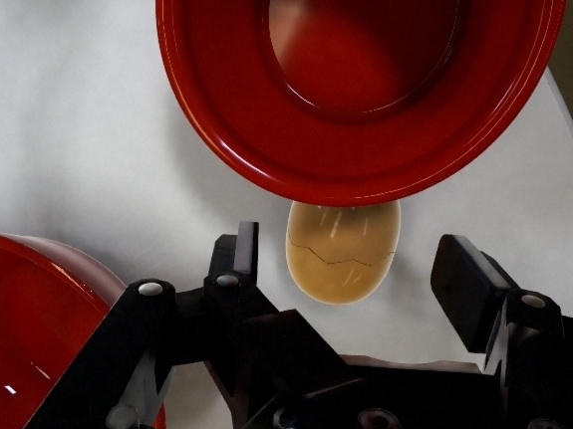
point (x=320, y=211) offset above or below gripper aim (wrist camera) - up: 10 mm
forward gap from the gripper tips along the approach axis to point (x=497, y=223) - 32 mm
sensor-to-point (x=320, y=211) distance - 176 mm
sideways alignment to point (x=320, y=211) - left: 8 mm
